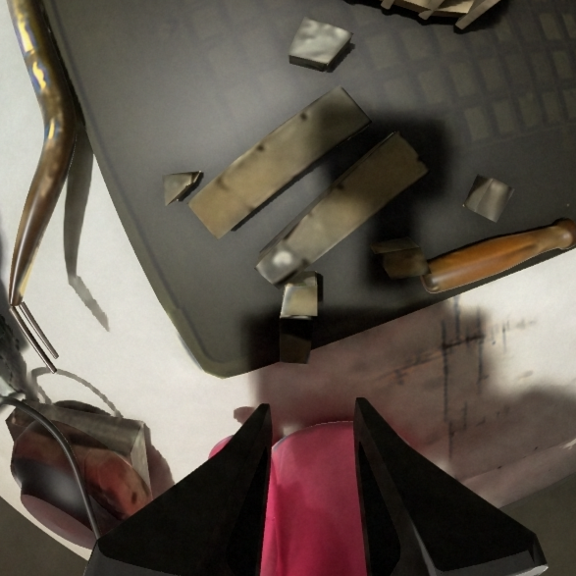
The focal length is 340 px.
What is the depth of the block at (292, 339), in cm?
14.4
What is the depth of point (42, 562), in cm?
65.8
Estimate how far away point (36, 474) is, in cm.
12.7
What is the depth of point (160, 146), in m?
0.113
